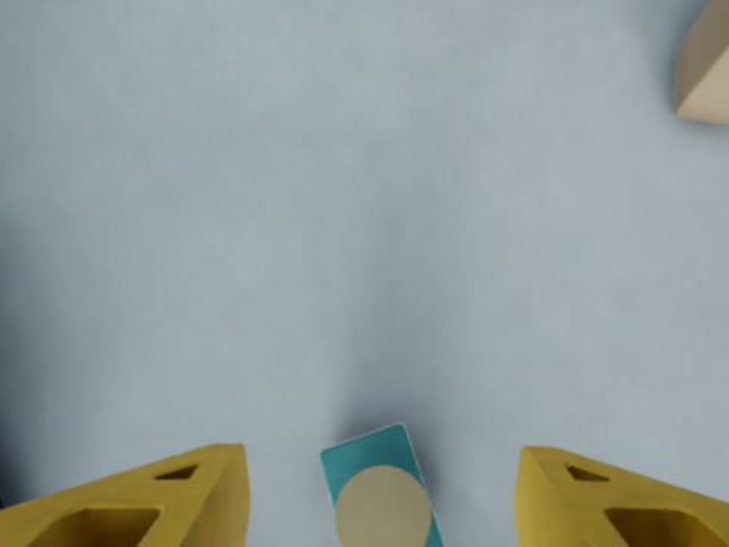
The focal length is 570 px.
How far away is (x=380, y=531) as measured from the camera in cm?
8.6

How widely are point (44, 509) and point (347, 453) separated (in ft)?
0.238

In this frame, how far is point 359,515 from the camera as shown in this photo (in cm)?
8.7

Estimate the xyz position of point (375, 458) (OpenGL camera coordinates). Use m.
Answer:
(0.003, -0.041, -0.129)

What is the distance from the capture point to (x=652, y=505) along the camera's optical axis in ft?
0.218

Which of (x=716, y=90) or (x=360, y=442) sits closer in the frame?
(x=360, y=442)

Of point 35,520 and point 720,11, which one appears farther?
point 720,11

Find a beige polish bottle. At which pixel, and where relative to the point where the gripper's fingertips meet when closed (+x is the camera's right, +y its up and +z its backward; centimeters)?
[726,61], offset (11.0, 9.6, -8.4)

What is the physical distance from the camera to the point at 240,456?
86 mm

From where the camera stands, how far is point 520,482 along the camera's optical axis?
0.089 meters

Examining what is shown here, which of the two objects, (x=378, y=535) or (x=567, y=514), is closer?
(x=567, y=514)

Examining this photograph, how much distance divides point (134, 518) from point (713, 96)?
20.9 centimetres

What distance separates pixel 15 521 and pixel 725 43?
208 millimetres

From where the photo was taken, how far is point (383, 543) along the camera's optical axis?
0.280 ft

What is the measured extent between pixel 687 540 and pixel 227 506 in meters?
0.058

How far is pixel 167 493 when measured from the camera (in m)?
0.070

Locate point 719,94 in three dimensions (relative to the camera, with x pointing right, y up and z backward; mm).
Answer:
(120, 60, -188)

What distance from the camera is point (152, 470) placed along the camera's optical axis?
76 millimetres
